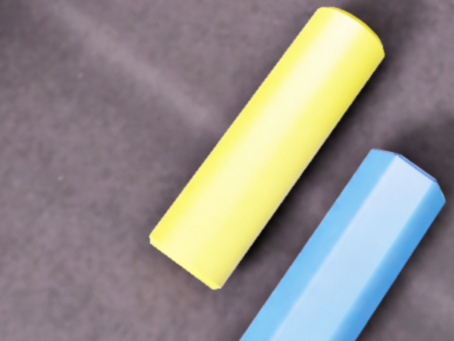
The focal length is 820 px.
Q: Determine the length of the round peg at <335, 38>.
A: Around 5.3 centimeters.
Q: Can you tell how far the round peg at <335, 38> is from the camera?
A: Around 14.8 centimeters.
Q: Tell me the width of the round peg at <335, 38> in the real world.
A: Around 1.5 centimeters.
